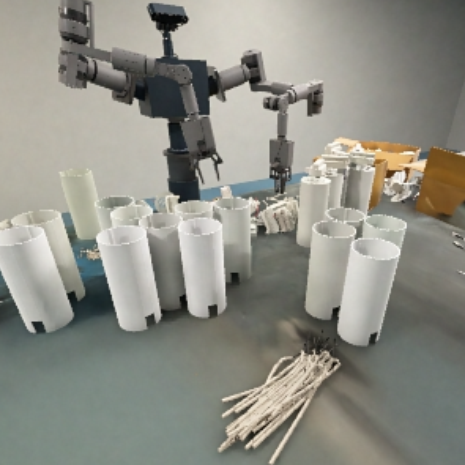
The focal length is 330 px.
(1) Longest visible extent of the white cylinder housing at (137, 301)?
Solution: 0.206 metres
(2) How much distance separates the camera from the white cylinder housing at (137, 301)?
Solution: 0.639 metres
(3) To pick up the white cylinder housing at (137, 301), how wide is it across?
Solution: 0.079 metres
